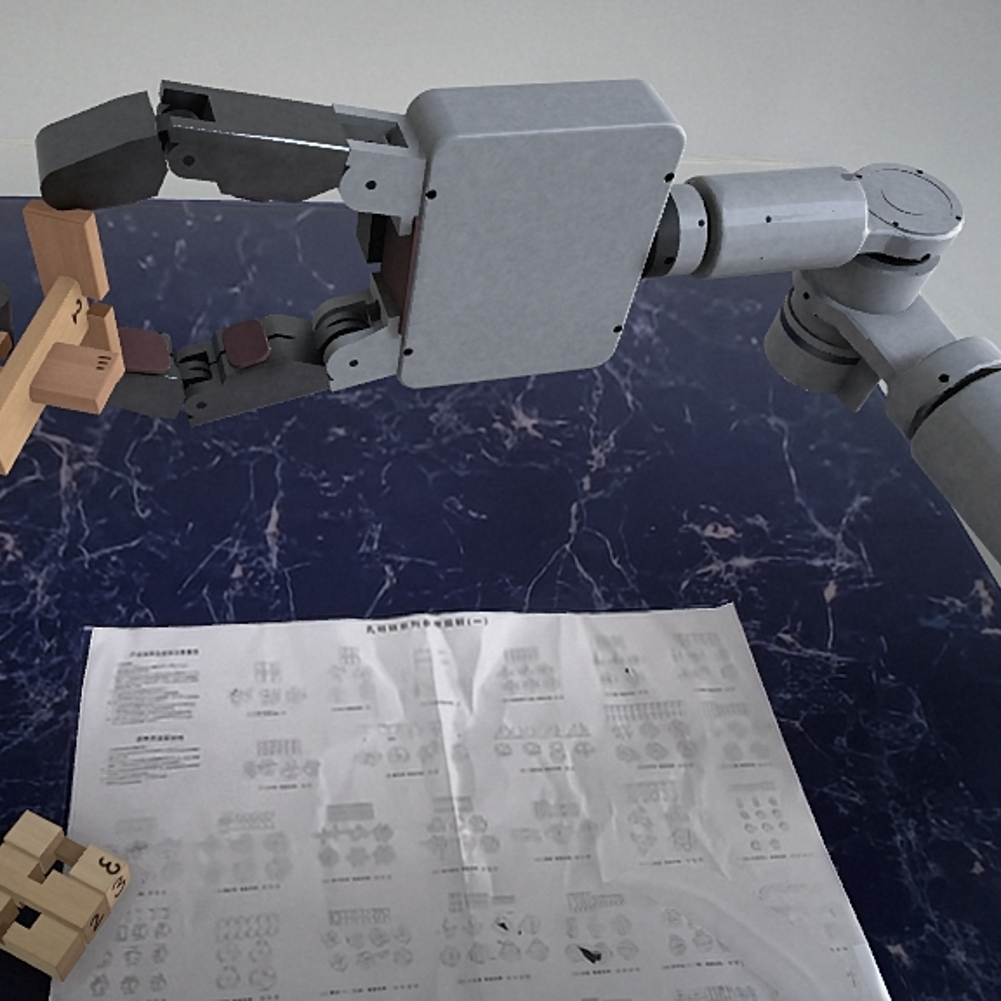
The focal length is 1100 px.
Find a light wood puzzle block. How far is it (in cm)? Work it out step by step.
Location: (96, 861)
Edges: (12, 829), (124, 888)
Apparent size = √((124 - 12)² + (888 - 829)²) = 127 px
Actual size ≈ 6.7 cm
Distance from the camera = focal length · actual size / apparent size = 1100 · 6.7 / 127 = 58.0 cm
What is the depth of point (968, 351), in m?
0.584
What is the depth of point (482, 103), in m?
0.491
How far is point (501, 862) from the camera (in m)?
0.602
